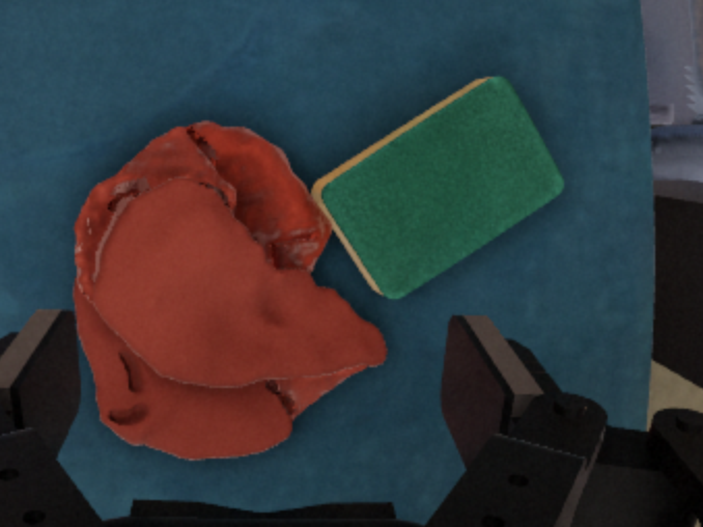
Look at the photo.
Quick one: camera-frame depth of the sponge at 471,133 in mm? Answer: 369mm.
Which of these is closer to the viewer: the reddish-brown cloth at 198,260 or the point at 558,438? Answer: The point at 558,438.
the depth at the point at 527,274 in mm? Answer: 415mm.
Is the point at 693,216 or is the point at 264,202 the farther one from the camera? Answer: The point at 693,216.
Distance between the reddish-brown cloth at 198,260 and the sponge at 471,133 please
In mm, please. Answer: 145mm.
